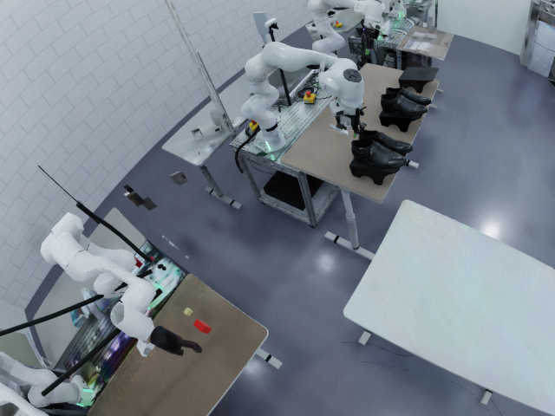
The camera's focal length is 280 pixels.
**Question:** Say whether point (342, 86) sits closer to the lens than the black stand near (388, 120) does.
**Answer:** yes

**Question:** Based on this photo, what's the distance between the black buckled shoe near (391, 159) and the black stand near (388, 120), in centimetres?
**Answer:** about 42.3 cm

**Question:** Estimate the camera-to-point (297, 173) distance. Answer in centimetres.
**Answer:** about 164.0 cm

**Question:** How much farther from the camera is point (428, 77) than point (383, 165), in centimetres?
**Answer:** about 31.7 cm

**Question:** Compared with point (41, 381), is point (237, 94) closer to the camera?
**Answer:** no

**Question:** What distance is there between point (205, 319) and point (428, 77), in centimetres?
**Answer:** about 192.4 cm

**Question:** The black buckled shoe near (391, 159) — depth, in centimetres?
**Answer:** about 113.6 cm

